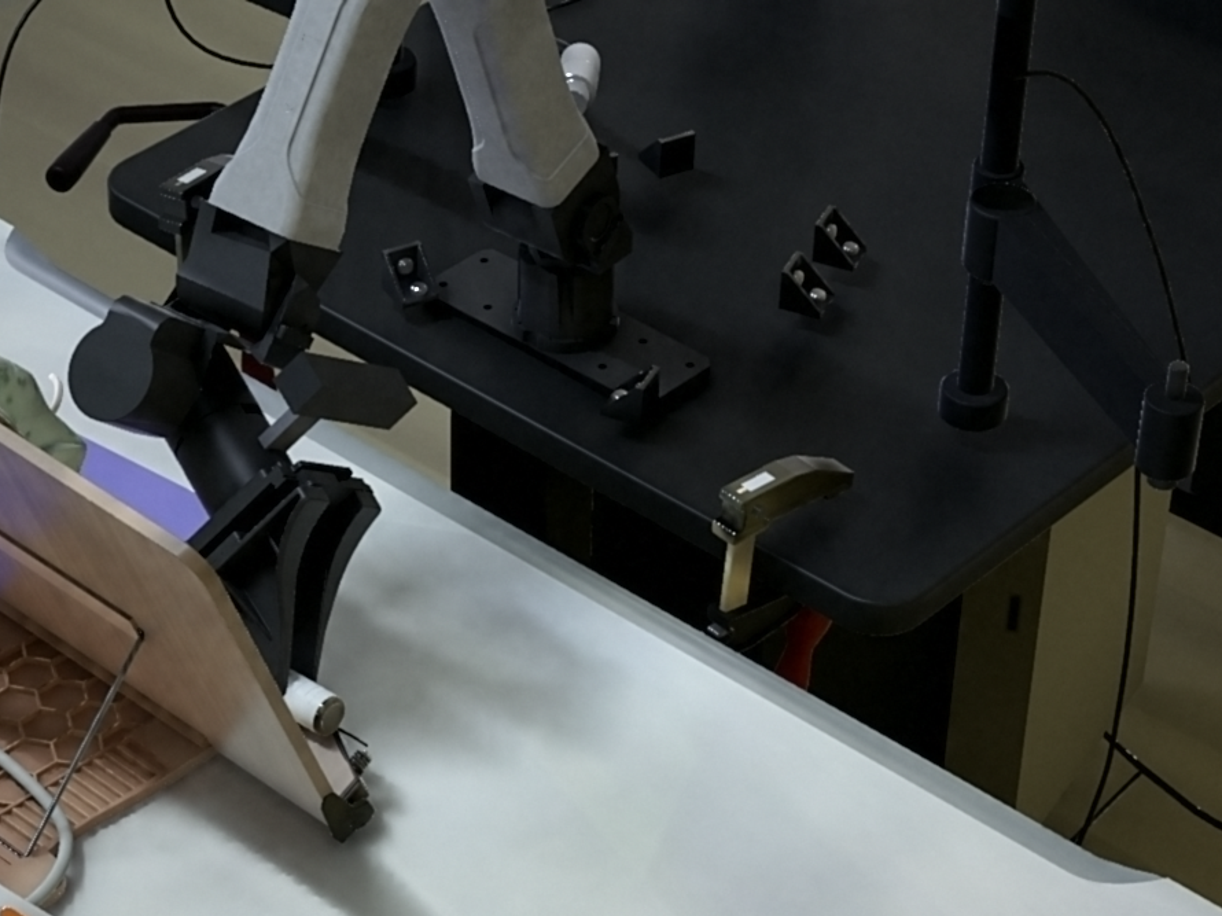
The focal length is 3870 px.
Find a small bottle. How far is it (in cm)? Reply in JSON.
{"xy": [319, 706], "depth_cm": 215.9}
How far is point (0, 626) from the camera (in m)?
2.29
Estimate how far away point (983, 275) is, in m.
2.32
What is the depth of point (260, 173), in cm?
218.8
